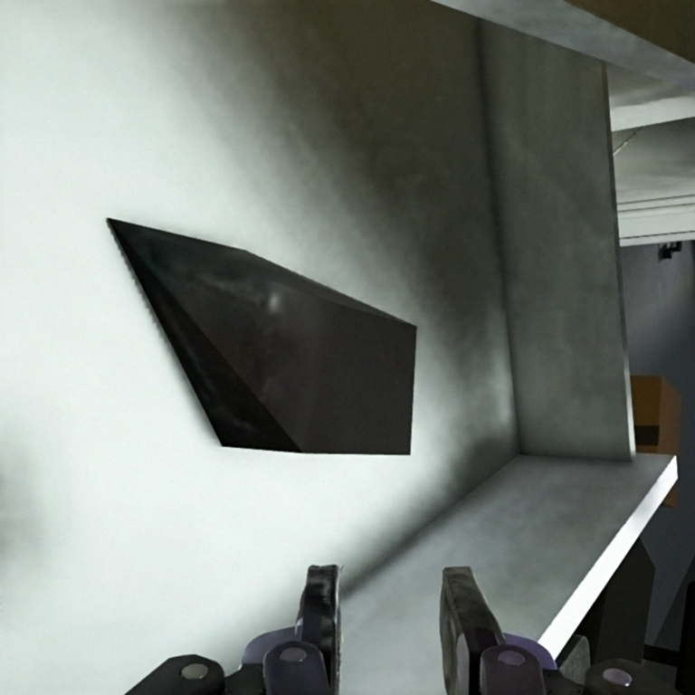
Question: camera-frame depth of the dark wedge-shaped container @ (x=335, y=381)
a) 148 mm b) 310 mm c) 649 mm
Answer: b) 310 mm

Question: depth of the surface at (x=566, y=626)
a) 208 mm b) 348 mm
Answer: b) 348 mm

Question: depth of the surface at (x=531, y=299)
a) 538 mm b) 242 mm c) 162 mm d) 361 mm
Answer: a) 538 mm

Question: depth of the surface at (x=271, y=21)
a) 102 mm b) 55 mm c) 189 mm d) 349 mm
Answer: d) 349 mm

